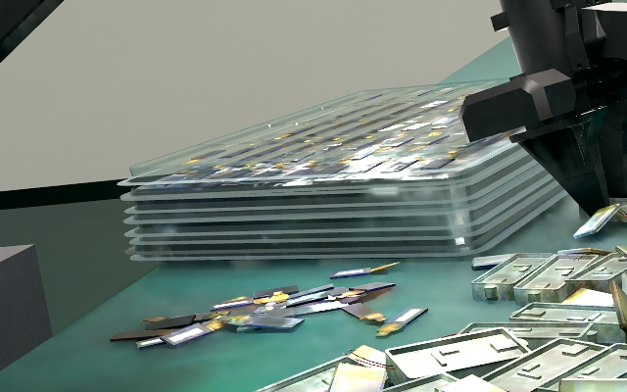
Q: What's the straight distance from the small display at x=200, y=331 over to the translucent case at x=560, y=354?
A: approximately 22.1 cm
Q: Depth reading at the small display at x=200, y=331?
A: approximately 67.7 cm
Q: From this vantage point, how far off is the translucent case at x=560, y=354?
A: approximately 53.5 cm
